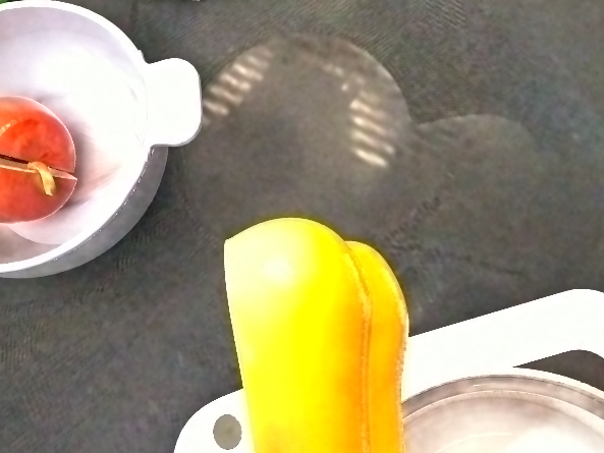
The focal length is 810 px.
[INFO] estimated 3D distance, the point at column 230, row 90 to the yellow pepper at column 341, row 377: 27.1 centimetres
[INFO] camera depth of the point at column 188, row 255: 35.6 centimetres
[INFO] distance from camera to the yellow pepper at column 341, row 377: 11.7 centimetres
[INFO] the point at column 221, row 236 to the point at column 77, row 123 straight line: 8.9 centimetres
